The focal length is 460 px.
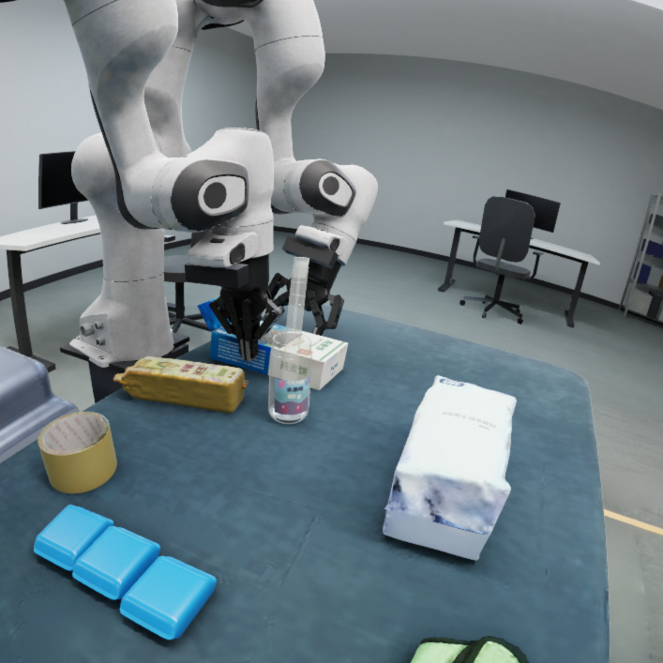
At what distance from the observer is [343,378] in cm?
75.8

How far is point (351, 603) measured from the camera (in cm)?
33.7

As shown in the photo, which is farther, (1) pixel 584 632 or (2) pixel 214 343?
(2) pixel 214 343

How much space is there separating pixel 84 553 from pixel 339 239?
61.2 cm

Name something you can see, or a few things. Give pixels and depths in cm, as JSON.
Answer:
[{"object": "white wipes pack", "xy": [443, 502], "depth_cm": 37.6}, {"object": "clear jar", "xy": [296, 366], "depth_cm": 57.4}, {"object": "yellow snack pack", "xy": [201, 386], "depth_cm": 61.1}, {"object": "yellow tape roll", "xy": [69, 440], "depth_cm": 49.5}]

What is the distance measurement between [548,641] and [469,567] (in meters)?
0.109

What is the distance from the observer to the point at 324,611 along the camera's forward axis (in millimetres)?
328

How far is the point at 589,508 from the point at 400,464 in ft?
0.943

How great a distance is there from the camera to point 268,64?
652 mm

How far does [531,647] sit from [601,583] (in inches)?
5.03

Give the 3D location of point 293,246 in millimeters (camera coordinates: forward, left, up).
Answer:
(770, 67, 145)

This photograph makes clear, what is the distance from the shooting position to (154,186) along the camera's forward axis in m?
0.519

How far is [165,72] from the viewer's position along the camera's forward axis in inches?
24.22

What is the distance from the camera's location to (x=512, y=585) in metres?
0.357

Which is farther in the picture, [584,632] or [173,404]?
[173,404]

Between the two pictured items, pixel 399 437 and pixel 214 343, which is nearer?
pixel 399 437

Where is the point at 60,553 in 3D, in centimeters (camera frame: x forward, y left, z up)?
(33.2, 25.6, -18.0)

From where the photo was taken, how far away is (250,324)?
2.248ft
